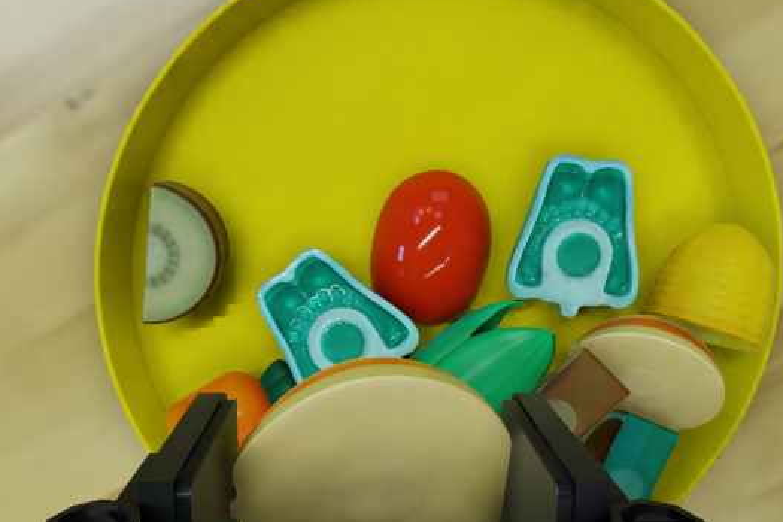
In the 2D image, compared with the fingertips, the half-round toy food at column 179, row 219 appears higher.
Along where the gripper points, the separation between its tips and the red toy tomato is 0.107 m.
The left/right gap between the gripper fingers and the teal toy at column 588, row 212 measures 0.081 m to the right.
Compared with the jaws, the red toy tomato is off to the right.
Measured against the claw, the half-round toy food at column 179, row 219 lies left.
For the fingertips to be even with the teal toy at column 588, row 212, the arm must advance 0.113 m.
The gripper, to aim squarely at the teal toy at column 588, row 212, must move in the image up.
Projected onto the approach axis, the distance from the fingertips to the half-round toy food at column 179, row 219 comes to 0.103 m.
